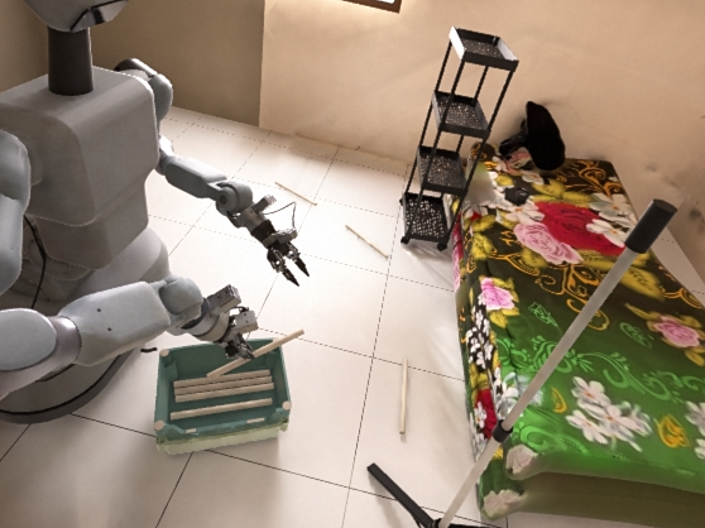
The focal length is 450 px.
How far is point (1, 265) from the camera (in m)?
0.602
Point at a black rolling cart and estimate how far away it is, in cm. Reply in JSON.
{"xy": [468, 129], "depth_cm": 162.6}
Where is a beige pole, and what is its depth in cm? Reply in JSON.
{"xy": [219, 409], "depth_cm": 115.1}
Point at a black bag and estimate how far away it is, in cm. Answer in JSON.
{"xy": [543, 137], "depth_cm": 220.3}
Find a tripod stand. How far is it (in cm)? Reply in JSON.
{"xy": [636, 245], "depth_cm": 52.0}
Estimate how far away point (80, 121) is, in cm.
79.0
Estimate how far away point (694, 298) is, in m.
1.567
